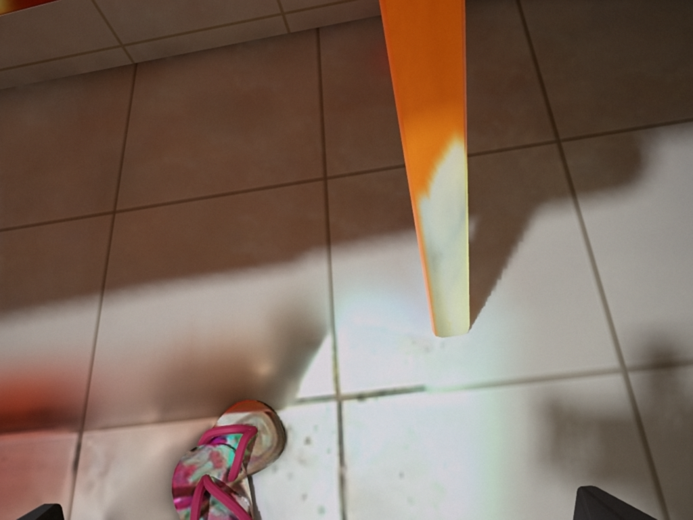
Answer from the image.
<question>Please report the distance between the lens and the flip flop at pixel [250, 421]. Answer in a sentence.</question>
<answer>The photo places the flip flop at pixel [250, 421] at a depth of 799 mm.</answer>
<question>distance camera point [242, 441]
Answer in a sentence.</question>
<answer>Point [242, 441] sits 761 mm from the camera.</answer>
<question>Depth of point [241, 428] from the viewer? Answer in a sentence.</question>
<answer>Looking through the camera, point [241, 428] is about 775 mm away.</answer>
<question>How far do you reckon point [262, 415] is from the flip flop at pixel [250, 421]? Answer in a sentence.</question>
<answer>The actual distance between point [262, 415] and the flip flop at pixel [250, 421] is close to 17 mm.</answer>
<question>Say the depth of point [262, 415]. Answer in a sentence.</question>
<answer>From where the picture was taken, point [262, 415] is about 800 mm away.</answer>
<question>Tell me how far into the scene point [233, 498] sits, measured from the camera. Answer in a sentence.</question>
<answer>The z-distance from the camera to point [233, 498] is 748 mm.</answer>
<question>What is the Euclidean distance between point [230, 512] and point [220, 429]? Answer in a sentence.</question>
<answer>The real-world distance between point [230, 512] and point [220, 429] is approximately 99 mm.</answer>
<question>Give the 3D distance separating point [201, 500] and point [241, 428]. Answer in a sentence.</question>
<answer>The 3D distance between point [201, 500] and point [241, 428] comes to 95 mm.</answer>
